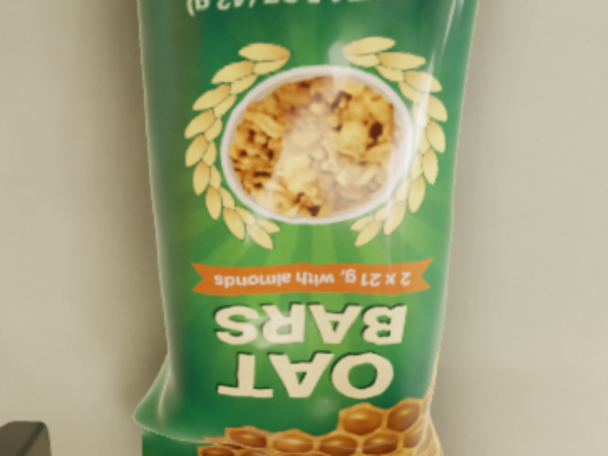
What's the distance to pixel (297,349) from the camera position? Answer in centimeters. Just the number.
15.6
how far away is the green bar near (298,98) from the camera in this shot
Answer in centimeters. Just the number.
12.9
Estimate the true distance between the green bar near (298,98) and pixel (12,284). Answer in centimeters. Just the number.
7.6
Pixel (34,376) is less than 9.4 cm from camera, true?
no
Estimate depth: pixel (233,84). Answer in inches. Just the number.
5.1
